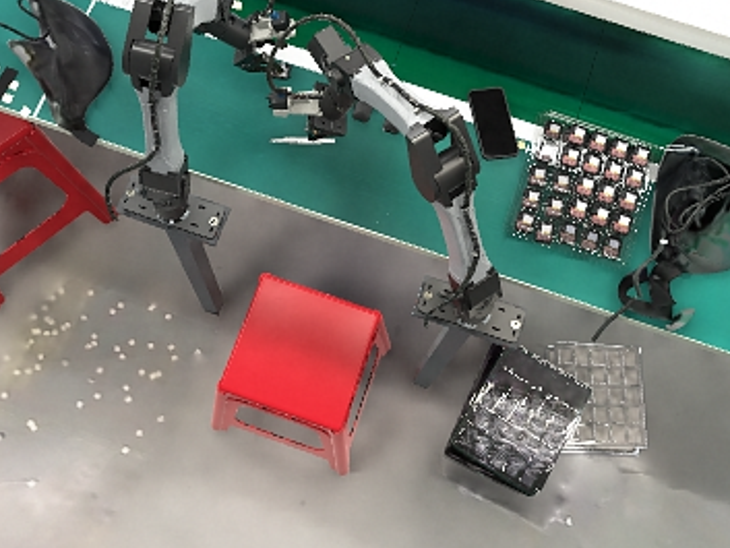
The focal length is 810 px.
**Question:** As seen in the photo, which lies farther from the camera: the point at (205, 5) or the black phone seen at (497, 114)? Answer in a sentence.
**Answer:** The black phone seen at (497, 114) is the farther one.

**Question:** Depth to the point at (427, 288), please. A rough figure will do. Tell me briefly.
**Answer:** 5 feet or so.

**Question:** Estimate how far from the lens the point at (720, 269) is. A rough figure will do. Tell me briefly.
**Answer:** 5 feet, roughly.

